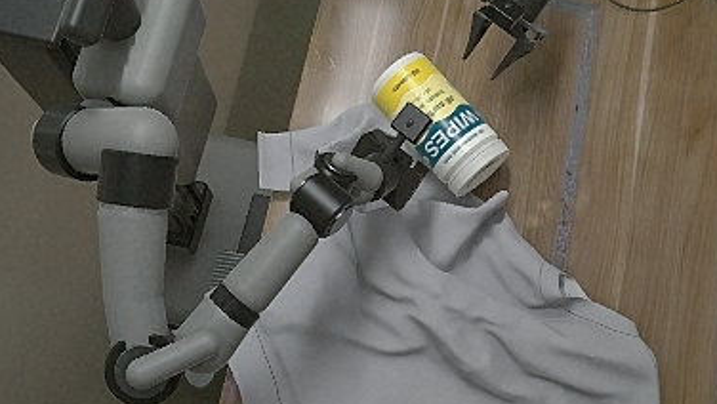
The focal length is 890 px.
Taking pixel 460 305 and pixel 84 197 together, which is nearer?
pixel 460 305

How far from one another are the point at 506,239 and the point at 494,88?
0.27m

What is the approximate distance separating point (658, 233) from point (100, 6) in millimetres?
892

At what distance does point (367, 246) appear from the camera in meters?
1.32

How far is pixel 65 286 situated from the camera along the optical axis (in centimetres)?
224.9

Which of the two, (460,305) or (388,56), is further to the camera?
(388,56)

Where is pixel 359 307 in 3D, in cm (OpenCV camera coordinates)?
(0.2, 15.8, 133.1)

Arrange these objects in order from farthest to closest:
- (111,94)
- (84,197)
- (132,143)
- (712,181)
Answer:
(84,197)
(712,181)
(111,94)
(132,143)

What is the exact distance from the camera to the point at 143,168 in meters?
1.01

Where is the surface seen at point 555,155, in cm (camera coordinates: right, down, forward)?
(31.7, -7.5, 141.9)

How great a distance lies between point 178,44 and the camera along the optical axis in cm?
113.8

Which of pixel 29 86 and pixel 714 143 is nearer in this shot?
pixel 29 86

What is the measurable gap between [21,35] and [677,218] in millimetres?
986

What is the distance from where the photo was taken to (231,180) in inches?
83.85

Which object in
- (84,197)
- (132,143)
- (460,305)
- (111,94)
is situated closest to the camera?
(132,143)

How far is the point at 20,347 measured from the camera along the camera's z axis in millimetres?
2206

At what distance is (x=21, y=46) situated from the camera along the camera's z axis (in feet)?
3.75

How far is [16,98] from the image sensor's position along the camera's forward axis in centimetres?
240.1

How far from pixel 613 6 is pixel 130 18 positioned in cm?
82.6

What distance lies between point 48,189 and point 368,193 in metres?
1.42

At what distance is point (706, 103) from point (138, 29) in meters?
0.91

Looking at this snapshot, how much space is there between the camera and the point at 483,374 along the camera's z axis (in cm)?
126.9

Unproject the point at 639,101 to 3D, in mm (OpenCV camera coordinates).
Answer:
(461, -164, 1445)
